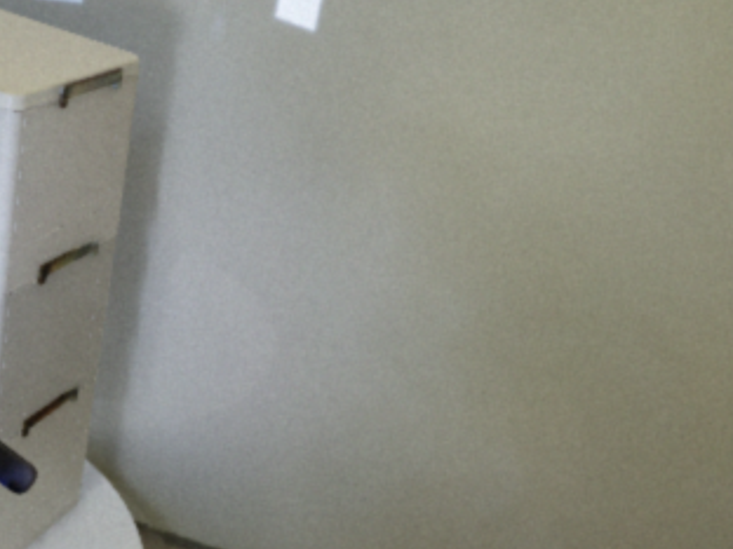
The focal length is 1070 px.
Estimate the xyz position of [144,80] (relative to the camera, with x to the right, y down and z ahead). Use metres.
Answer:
(-0.362, -0.317, 1.719)

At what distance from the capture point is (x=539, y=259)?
1.74 m

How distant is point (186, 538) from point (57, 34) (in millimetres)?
1031

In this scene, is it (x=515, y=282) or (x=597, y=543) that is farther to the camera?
(x=597, y=543)

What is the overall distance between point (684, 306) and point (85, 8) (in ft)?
3.48

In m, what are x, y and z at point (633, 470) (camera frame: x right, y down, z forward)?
(0.446, 0.331, 1.864)

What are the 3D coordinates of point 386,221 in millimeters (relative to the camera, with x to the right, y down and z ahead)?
(31, -86, 1752)

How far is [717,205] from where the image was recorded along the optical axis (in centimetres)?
165.9

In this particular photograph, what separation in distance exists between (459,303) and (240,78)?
51.4cm

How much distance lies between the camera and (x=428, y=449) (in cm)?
191.3

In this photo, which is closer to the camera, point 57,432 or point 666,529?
point 57,432

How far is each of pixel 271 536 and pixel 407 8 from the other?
1.03m

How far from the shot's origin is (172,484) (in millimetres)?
2038

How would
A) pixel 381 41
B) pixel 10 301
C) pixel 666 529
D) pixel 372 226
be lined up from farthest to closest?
1. pixel 666 529
2. pixel 372 226
3. pixel 381 41
4. pixel 10 301

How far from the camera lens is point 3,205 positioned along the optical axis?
1349 mm

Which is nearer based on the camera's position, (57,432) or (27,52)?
(27,52)

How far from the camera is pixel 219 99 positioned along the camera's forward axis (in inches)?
67.41

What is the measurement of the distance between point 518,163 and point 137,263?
67.7 cm

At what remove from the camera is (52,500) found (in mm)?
1772

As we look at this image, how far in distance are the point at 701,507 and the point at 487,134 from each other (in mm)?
743

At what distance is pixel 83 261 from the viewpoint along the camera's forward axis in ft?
5.17

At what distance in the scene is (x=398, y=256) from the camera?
1.77 m

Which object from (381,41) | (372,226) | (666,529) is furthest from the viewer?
(666,529)
